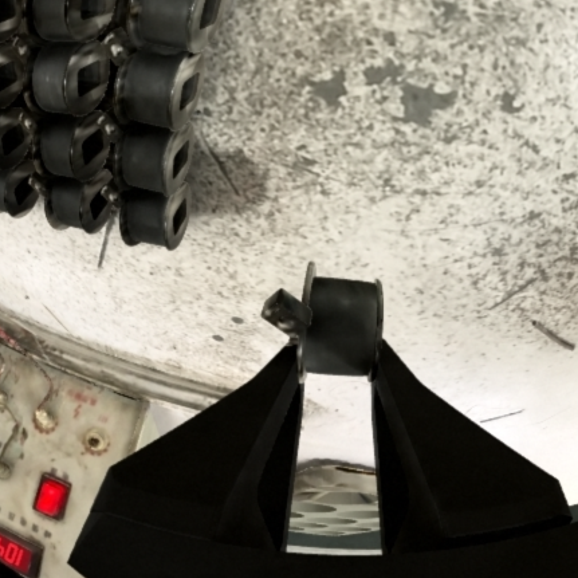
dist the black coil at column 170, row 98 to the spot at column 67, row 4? 2.0 in
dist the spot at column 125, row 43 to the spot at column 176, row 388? 10.8 in
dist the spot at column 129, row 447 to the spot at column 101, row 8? 11.9 in
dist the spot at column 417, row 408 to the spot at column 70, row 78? 5.7 in
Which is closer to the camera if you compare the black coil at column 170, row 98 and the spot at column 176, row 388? the black coil at column 170, row 98
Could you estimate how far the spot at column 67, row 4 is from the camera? 3.2 in
